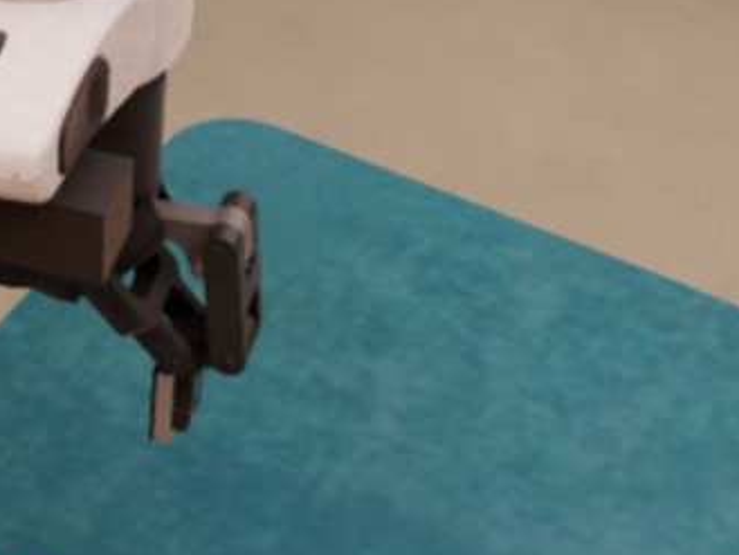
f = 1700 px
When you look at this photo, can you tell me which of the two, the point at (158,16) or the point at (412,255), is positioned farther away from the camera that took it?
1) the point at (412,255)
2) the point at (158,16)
1)
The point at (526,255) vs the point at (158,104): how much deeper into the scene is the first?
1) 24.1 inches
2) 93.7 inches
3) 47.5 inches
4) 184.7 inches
1)
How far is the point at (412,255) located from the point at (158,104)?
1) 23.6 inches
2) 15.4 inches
1)
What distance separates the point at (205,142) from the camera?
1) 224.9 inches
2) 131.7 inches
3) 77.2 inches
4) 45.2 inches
4)
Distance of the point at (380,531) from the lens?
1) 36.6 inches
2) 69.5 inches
1)
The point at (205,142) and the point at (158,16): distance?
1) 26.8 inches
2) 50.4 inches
1)
